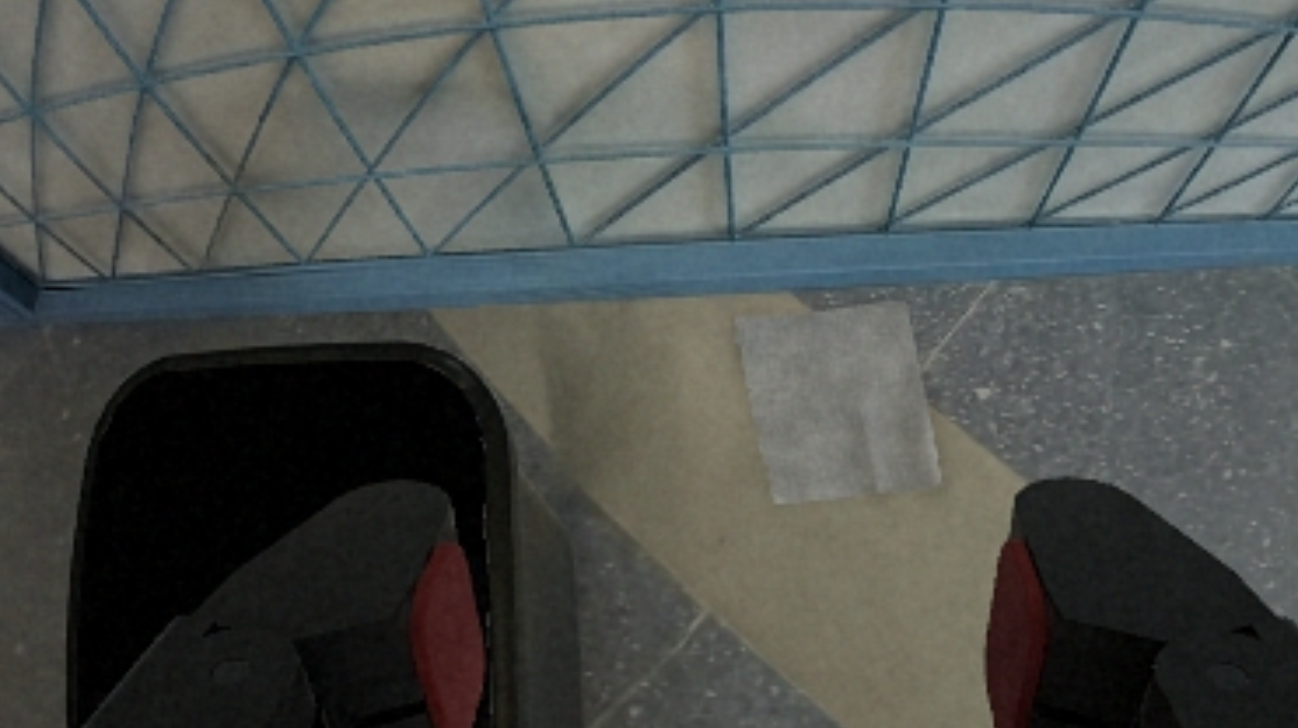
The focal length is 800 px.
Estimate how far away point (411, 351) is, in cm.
29.8
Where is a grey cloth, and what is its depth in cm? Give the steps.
Pixel: (820, 442)
Opposite edges: (752, 418), (922, 386)
Size in pixels = sqrt((922 - 752)^2 + (418 - 386)^2) = 173 px
Physical size: about 11.9 cm
Distance = focal length * physical size / size in pixels = 800 * 11.9 / 173 = 55.0 cm
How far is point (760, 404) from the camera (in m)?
0.53
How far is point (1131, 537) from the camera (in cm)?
12.3
